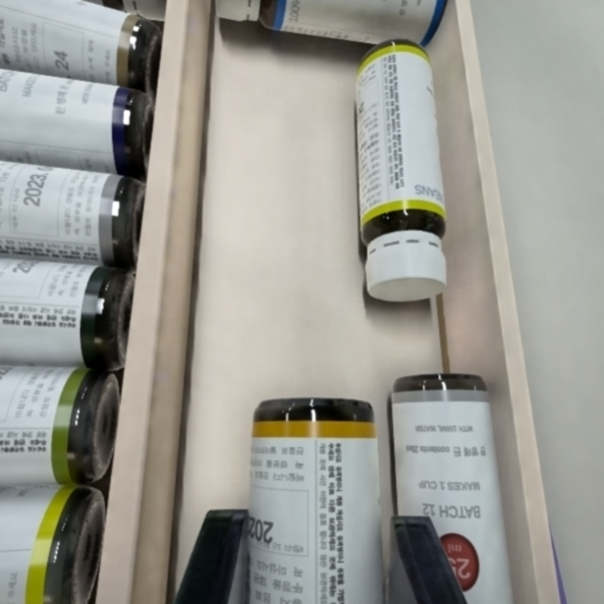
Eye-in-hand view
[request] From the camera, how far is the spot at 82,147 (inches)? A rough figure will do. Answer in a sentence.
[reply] Measured from the camera, the spot at 82,147 is 4 inches away.
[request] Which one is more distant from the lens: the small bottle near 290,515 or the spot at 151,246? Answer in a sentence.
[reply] Of the two, the small bottle near 290,515 and the spot at 151,246, the farther is the spot at 151,246.
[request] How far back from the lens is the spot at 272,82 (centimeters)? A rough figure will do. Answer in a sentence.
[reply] The spot at 272,82 has a depth from the camera of 14 centimeters.
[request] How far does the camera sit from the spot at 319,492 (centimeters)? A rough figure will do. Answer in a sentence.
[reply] From where the picture was taken, the spot at 319,492 is about 6 centimeters away.
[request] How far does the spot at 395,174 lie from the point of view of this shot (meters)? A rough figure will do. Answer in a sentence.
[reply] Along the camera's viewing axis, the spot at 395,174 is 0.11 meters out.
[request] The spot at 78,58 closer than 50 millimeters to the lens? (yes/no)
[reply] no
